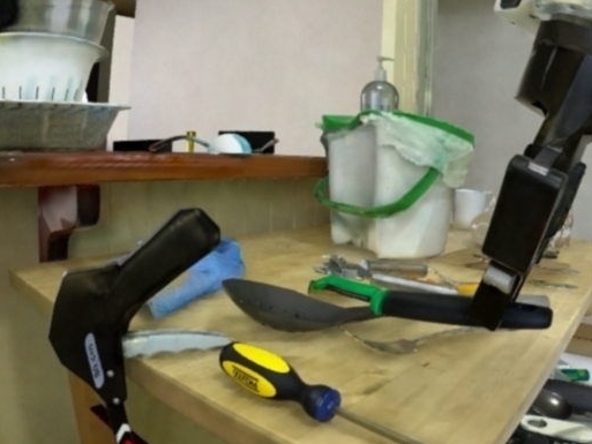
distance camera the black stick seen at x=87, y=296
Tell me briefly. The depth is 33.2cm.
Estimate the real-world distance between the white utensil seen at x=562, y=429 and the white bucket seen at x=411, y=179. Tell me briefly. The distance is about 43.2cm.
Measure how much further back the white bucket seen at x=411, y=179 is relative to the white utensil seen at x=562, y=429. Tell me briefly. Around 20.8cm deeper.
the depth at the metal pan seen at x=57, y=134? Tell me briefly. That's 53.6cm.
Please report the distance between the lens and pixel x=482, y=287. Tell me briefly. I'd estimate 25.8cm.
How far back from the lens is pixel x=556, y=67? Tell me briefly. 21.3cm from the camera.
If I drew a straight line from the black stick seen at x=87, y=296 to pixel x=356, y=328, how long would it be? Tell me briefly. 24.5cm or so.
